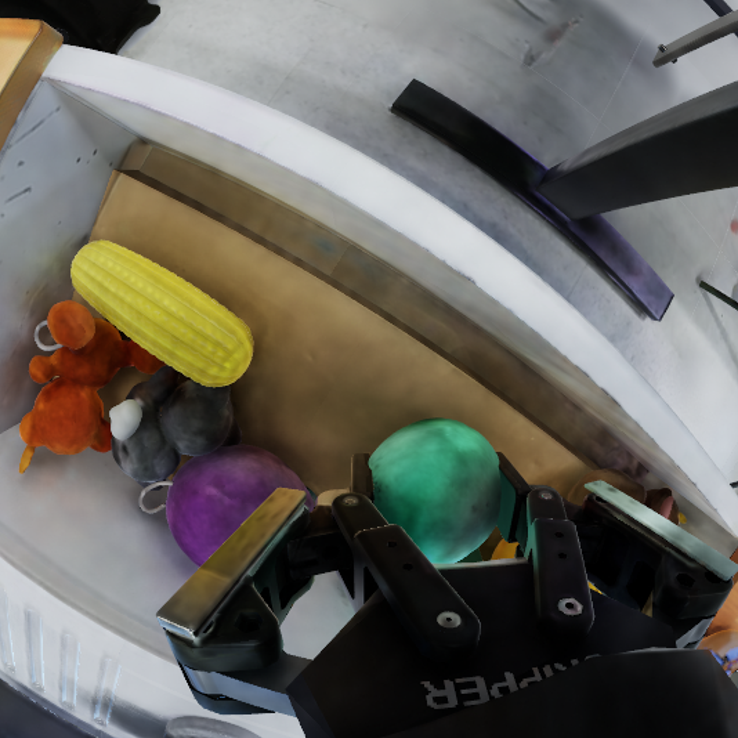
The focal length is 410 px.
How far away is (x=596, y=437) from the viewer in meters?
0.20

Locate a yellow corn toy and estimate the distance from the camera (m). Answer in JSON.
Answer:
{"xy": [115, 292], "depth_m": 0.134}

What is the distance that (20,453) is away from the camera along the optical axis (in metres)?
0.14

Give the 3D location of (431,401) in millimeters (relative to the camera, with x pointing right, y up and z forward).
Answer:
(28, -14, 180)

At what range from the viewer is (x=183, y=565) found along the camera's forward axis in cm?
14.7

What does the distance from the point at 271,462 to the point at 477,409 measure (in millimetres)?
94

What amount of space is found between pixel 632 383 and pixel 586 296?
25.97 inches

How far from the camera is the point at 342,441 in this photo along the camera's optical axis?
0.19 meters

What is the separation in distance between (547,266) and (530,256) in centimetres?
3.8

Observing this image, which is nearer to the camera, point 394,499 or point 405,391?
point 394,499

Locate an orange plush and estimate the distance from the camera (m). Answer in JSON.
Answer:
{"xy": [68, 395], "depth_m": 0.137}

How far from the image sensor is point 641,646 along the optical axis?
0.180 feet

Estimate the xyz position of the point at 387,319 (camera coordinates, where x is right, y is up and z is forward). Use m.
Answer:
(0.008, 0.021, 0.168)

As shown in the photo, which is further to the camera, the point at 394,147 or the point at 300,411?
the point at 394,147

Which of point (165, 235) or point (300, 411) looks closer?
point (165, 235)

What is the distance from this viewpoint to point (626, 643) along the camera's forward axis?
0.06m

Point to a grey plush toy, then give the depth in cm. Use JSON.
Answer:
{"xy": [209, 423], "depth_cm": 15.3}

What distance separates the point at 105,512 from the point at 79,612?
0.187 ft

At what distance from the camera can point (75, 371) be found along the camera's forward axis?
14.0 centimetres

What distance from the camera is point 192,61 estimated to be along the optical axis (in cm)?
54.4
